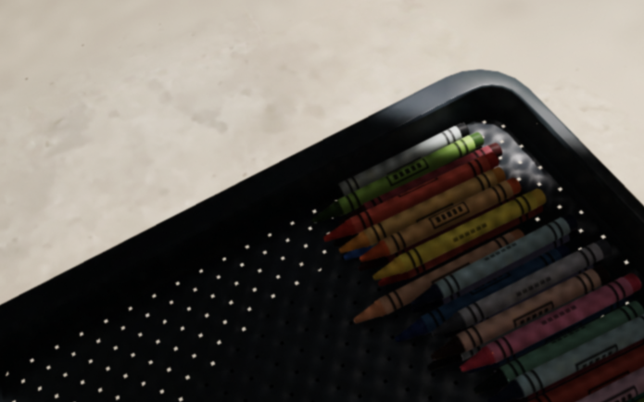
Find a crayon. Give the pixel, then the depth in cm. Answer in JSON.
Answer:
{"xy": [616, 394], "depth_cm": 26.1}

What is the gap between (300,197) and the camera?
34.3 centimetres

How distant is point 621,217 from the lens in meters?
0.302

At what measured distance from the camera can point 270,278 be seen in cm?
33.0

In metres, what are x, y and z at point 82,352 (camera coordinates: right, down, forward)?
(-0.115, 0.073, 0.326)

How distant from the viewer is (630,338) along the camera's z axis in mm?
272

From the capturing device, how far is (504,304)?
11.38 inches

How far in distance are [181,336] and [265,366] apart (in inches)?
1.77

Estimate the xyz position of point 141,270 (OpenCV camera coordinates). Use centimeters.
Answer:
(-8.7, 3.4, 32.7)

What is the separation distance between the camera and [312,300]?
32.1 centimetres

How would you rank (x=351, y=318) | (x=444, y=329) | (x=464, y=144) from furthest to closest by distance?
(x=464, y=144), (x=351, y=318), (x=444, y=329)

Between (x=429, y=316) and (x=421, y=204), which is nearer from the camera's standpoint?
(x=429, y=316)

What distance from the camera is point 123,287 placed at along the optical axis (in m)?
0.330

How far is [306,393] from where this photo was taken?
297 millimetres

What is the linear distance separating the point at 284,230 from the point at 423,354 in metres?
0.094

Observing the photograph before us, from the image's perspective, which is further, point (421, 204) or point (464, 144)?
point (464, 144)

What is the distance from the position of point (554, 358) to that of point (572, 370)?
0.012 meters

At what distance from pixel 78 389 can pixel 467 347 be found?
180 millimetres
